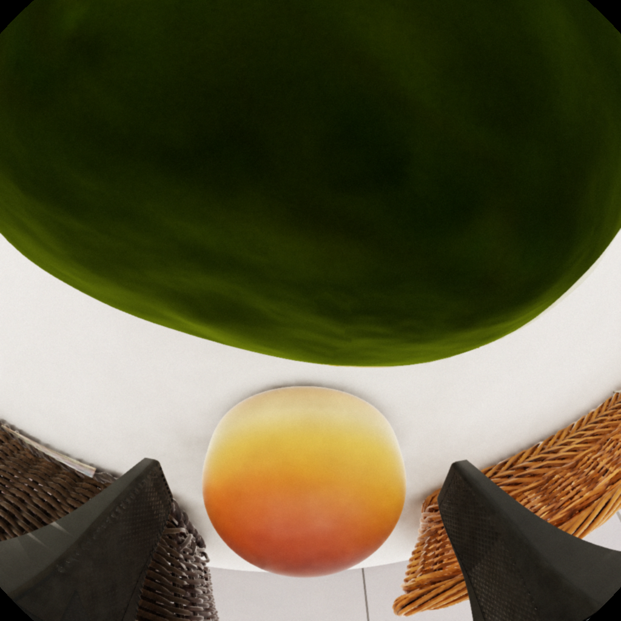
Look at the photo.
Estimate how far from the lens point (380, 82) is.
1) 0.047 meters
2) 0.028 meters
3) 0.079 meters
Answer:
1
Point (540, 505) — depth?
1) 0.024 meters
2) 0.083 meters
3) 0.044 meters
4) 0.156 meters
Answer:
2
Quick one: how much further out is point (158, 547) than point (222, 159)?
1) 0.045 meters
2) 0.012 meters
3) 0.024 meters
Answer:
1
